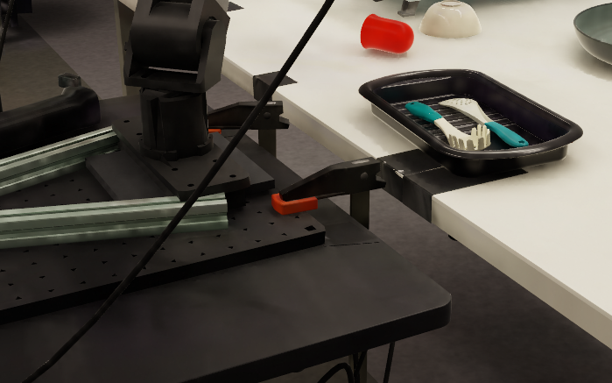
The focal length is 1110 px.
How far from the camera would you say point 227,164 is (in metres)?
1.023

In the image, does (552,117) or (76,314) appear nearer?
(76,314)

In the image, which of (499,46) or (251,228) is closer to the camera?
(251,228)

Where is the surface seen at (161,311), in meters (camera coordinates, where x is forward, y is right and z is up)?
(0.875, -0.112, -0.093)

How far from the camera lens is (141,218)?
0.959 metres

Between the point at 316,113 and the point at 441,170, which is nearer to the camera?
the point at 441,170

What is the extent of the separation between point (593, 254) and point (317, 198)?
259mm

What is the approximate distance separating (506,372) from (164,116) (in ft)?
4.188

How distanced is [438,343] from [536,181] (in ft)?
4.044

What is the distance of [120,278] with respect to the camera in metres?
0.899

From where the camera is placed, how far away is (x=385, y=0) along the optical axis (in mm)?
1617

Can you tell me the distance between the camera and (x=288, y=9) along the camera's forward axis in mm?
1583

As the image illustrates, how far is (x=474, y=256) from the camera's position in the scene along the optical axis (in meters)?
2.537

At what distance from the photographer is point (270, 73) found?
1.322m

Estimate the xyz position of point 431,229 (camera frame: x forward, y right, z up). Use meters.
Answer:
(2.668, 0.302, -0.091)

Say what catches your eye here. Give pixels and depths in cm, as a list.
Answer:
- large grey-green dish (603,33): 141.6 cm
- pasta spoon (456,139): 106.2 cm

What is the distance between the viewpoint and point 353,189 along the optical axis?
1.027 meters

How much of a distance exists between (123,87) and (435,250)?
2.814ft
